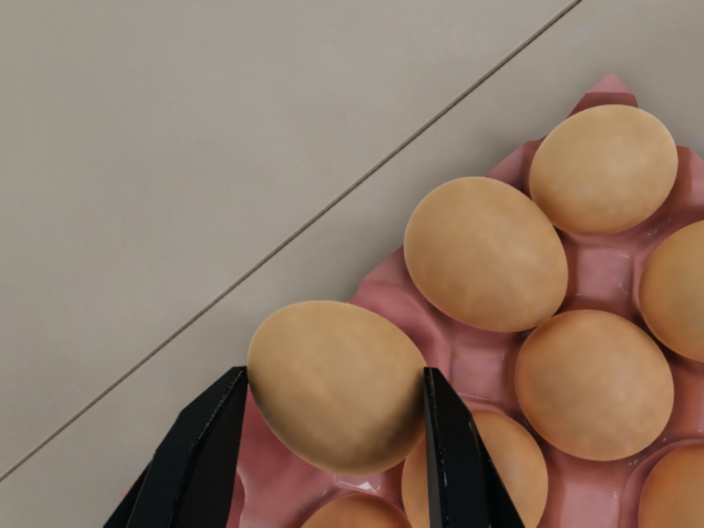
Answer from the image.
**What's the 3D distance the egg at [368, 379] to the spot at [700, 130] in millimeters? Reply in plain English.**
About 157 millimetres.

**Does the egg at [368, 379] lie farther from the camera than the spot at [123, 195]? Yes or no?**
no

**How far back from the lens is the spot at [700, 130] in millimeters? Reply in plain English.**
Maybe 163 millimetres.

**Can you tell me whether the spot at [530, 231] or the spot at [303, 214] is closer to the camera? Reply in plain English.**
The spot at [530, 231].

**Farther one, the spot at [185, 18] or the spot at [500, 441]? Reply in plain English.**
the spot at [185, 18]

